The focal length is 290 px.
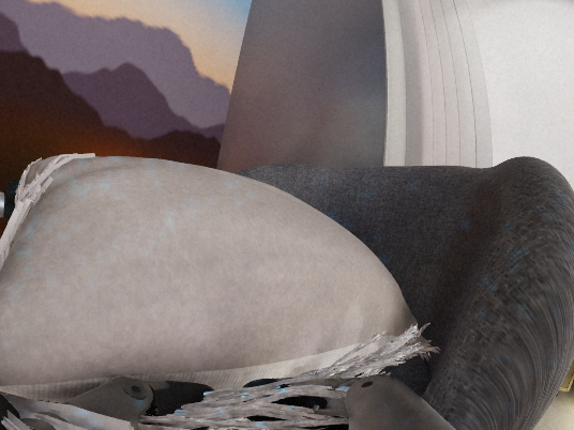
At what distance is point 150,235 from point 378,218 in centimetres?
65.1

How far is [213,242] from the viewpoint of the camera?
0.271 feet

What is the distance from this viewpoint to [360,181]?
74.1 cm

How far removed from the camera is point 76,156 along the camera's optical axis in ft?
0.310

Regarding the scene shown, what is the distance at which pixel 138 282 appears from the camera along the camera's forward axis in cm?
6.0

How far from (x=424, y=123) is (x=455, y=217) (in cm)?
98.9

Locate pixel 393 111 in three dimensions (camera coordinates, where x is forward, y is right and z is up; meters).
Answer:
(0.986, 0.403, 0.368)

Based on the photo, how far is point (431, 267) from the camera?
0.519 meters

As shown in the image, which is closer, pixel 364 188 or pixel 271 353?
pixel 271 353

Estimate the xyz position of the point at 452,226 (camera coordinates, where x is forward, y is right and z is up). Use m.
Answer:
(0.510, 0.324, -0.025)

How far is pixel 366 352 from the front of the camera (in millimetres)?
171

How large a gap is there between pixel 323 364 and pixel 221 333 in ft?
0.229

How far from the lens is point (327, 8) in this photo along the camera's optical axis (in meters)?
1.102

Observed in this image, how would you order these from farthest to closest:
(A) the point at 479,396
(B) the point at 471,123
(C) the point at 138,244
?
(B) the point at 471,123, (A) the point at 479,396, (C) the point at 138,244

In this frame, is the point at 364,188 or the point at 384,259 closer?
the point at 384,259

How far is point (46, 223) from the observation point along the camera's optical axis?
57 mm

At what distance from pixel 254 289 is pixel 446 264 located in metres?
0.506
